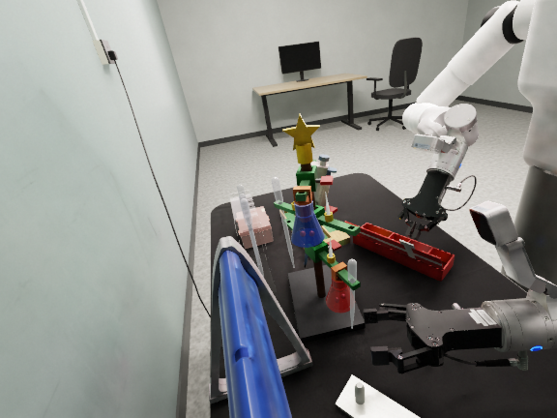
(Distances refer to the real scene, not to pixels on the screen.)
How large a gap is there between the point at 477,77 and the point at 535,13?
21.0 centimetres

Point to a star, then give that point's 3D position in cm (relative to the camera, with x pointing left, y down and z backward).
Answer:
[303, 147], at (-3.9, -8.8, -40.1)

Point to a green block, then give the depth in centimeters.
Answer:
(323, 249), 48.7 centimeters

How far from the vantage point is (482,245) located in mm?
1620

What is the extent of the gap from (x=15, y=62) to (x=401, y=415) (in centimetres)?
102.1

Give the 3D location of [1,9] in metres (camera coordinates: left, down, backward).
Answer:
(0.606, -0.444, -0.694)

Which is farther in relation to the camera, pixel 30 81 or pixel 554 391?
pixel 30 81

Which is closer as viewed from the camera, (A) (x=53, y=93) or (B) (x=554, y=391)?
(B) (x=554, y=391)

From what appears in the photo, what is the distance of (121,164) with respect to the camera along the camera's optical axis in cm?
116.8

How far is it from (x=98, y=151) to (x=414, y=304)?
1.043 metres

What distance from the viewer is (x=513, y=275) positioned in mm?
294

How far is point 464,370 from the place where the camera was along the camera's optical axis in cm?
40.2

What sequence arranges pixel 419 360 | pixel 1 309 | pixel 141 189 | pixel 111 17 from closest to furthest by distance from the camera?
1. pixel 419 360
2. pixel 1 309
3. pixel 141 189
4. pixel 111 17

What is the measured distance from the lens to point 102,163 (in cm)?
100.9

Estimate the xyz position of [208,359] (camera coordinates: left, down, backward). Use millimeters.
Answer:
(308, 694, -1339)

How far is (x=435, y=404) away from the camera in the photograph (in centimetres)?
37.4

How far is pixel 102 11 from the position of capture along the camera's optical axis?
4.641 feet

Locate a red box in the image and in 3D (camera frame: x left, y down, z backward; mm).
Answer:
[437, 262], at (-314, 104, -518)

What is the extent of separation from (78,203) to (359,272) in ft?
2.445

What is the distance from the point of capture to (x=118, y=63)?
1453 millimetres
